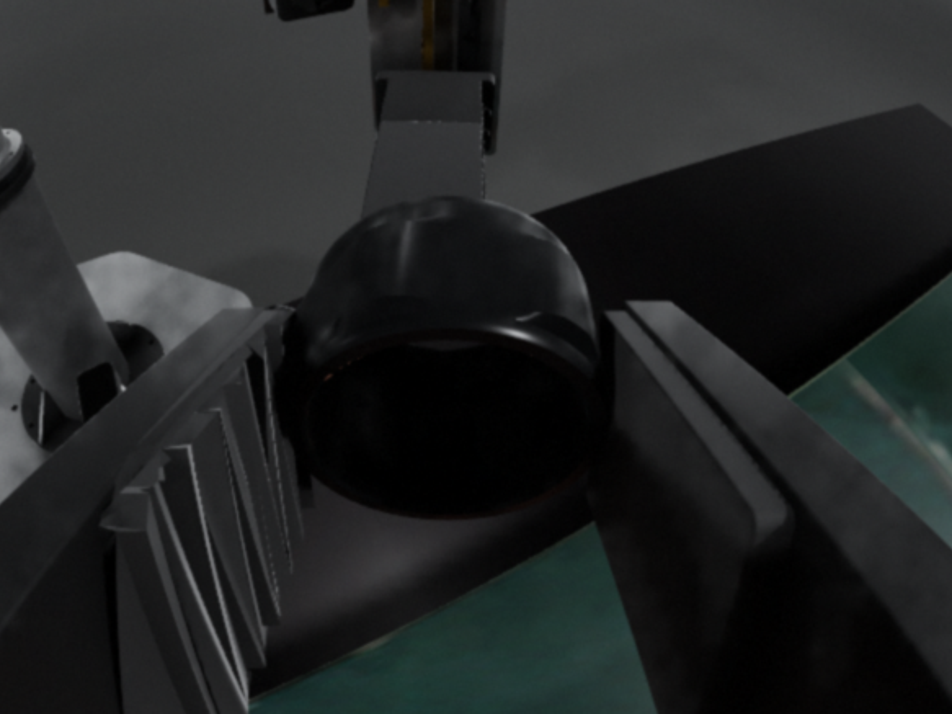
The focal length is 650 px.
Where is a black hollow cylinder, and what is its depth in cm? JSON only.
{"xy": [346, 404], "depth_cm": 8.9}
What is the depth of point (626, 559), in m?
0.07
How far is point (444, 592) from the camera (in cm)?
101.9
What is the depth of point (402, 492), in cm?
8.8
